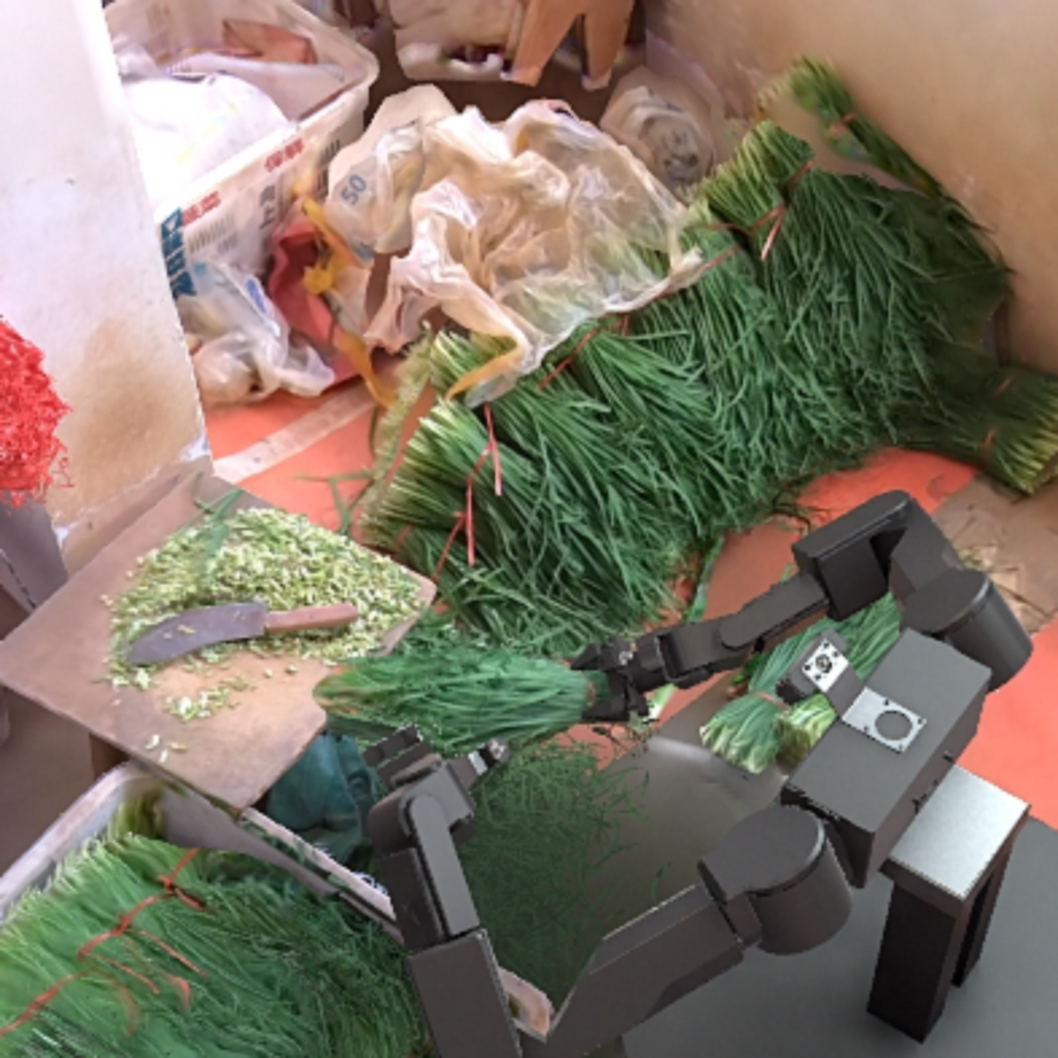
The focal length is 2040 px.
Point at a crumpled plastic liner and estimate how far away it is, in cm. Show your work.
Pixel: (537, 181)
Edge pixels: (379, 309), (632, 154)
Size in the image = sqrt((632 - 379)^2 + (309 - 154)^2) = 297 px
Real size: about 46.5 cm
Distance from the camera = focal length * real size / size in the image = 2040 * 46.5 / 297 = 319.4 cm
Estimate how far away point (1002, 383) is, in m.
3.454
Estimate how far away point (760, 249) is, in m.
3.267
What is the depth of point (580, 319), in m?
3.161
